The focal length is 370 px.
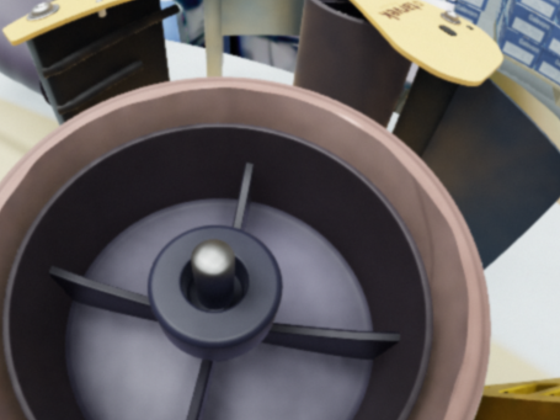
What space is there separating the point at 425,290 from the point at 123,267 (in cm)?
6.5

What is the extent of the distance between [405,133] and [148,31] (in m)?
0.09

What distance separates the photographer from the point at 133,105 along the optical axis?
2.63 inches

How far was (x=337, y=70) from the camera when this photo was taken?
10.9 centimetres

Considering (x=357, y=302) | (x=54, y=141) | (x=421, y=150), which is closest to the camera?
(x=54, y=141)

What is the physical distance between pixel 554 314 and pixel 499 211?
55 millimetres

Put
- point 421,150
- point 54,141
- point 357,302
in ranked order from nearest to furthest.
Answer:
point 54,141 → point 357,302 → point 421,150

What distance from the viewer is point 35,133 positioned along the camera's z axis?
0.15m

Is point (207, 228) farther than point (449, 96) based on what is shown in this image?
No

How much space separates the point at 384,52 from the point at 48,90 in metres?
0.10

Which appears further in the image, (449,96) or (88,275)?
(449,96)

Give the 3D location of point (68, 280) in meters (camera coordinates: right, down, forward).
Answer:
(-0.041, 0.013, 0.063)

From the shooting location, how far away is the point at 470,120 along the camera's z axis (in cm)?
9.7

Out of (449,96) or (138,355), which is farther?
(449,96)

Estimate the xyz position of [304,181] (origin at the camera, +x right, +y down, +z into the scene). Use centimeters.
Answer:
(0.5, -0.6, 8.2)

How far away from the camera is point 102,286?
0.214 ft

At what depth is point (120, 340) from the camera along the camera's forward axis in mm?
70

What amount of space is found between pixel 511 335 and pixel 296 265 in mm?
82

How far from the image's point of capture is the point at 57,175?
0.06 m

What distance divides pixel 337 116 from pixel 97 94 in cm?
8.1

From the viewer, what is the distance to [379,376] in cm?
6.6

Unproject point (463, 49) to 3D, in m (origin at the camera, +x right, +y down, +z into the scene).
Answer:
(0.049, -0.043, 0.085)

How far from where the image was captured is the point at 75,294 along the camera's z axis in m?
0.07
